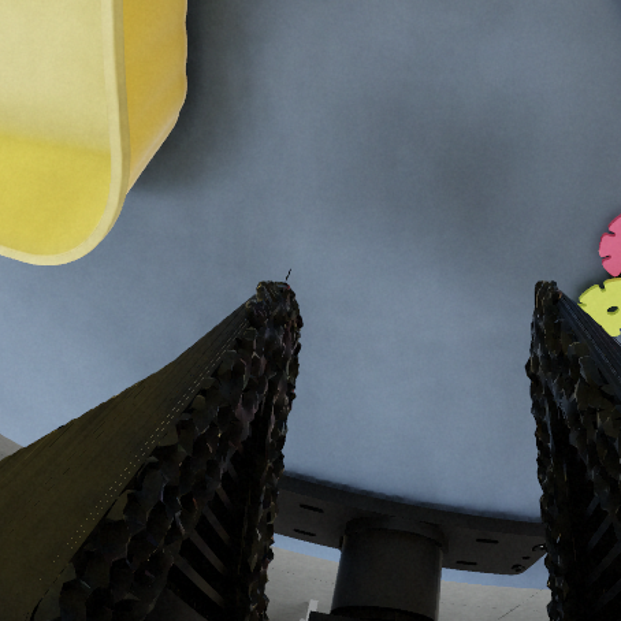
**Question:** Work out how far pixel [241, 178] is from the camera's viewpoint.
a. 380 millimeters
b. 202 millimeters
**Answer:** b

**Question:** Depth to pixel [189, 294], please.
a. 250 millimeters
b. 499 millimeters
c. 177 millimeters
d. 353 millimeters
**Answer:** a

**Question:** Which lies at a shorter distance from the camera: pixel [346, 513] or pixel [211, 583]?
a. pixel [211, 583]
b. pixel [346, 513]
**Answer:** a

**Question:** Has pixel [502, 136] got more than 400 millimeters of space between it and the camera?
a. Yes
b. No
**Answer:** b

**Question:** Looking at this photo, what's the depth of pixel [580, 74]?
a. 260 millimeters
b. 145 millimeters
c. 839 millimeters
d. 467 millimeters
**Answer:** b

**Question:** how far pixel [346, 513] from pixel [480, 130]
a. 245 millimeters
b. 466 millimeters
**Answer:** a

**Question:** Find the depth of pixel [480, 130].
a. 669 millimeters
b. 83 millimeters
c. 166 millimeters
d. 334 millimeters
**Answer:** c

